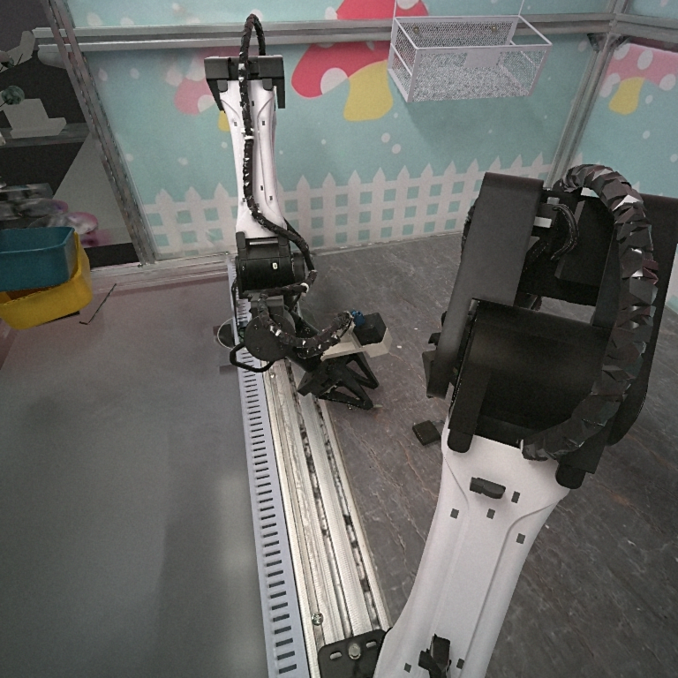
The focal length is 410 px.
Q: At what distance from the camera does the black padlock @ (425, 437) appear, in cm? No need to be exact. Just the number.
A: 58
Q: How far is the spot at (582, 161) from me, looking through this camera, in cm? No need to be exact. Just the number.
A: 101
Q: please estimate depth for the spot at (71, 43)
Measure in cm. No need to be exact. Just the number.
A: 66
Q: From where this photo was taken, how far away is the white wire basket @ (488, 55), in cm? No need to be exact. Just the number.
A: 69
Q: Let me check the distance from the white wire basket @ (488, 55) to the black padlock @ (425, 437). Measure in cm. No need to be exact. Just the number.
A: 64
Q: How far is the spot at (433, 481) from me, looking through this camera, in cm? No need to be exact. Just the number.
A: 55
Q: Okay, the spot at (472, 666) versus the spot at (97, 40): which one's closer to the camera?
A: spot at (472, 666)
